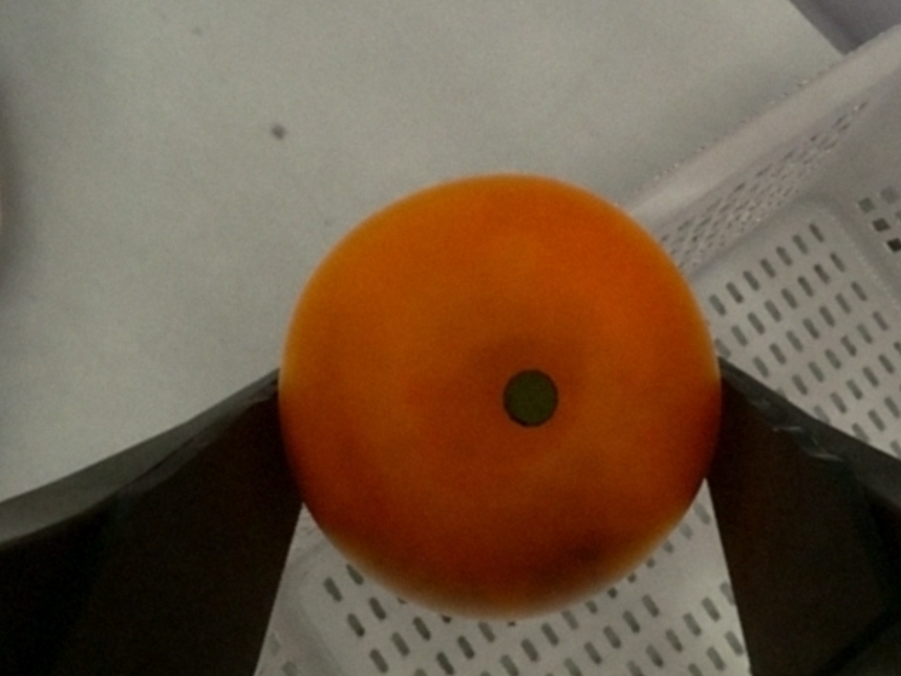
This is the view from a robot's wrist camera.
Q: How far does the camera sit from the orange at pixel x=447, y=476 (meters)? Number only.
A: 0.097
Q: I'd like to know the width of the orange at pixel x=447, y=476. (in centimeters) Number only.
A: 6.7
